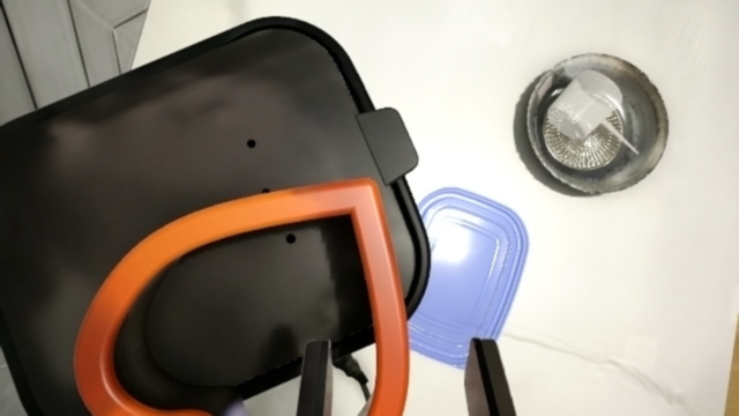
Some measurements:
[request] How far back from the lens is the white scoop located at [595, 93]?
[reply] 39.4cm
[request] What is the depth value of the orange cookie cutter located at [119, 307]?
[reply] 12.8cm
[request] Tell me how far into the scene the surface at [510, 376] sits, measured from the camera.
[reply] 42.0cm
